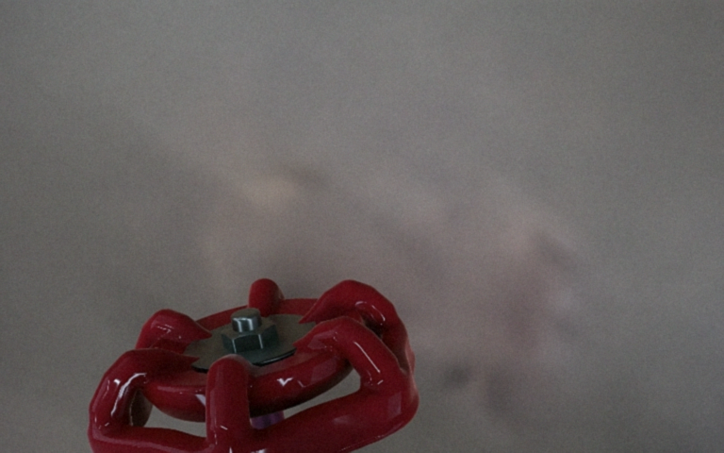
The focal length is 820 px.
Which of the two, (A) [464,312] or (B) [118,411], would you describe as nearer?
(B) [118,411]

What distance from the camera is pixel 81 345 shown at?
21.6cm

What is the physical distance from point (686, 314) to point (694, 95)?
5.6 centimetres

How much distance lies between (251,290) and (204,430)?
0.276ft

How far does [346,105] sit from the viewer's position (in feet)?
0.687

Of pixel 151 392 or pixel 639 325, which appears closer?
pixel 151 392

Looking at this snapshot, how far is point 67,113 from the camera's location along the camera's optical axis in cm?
21.2

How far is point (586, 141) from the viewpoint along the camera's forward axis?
0.208 metres

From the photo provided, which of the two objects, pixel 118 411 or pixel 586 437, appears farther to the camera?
pixel 586 437

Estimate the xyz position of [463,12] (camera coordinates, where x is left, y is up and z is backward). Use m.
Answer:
(-0.026, 0.054, -0.207)

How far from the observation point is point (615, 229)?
21.0 centimetres

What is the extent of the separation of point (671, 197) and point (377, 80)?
8.1 cm

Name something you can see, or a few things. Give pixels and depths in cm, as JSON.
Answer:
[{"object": "valve", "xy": [314, 352], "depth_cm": 12.1}]

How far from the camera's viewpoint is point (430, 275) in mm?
212

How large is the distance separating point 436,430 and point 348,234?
5.7cm

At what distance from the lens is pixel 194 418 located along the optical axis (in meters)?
0.118

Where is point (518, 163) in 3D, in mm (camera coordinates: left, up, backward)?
(-40, 16, -209)

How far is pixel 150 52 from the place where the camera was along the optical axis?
0.210m
